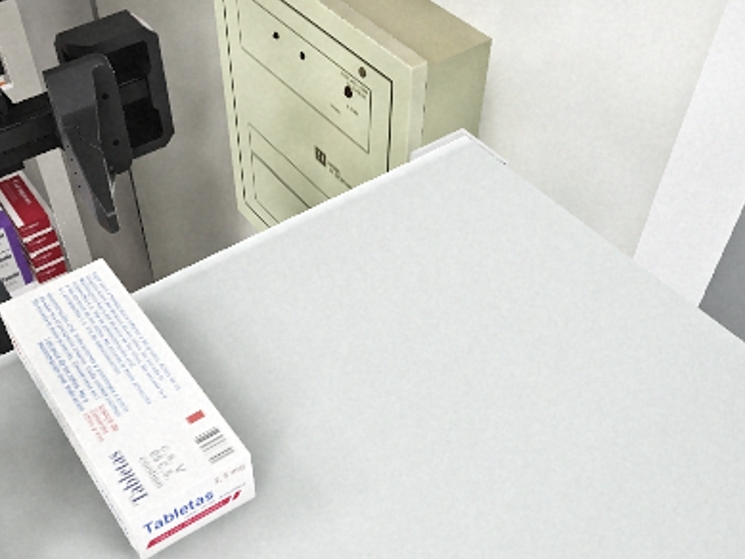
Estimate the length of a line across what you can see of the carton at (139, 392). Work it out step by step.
Physical size ≈ 4.6 cm
Edges: (67, 436), (183, 367)
Size in the image = √((183 - 67)² + (436 - 367)²) = 135 px
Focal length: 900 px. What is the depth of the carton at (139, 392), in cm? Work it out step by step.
Depth = focal length · physical size / size in the image = 900 · 4.6 / 135 = 30.7 cm
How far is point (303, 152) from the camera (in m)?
1.021
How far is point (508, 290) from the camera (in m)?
0.349
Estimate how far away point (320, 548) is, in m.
0.284
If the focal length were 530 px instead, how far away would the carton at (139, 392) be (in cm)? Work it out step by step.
Depth = focal length · physical size / size in the image = 530 · 4.6 / 135 = 18.1 cm
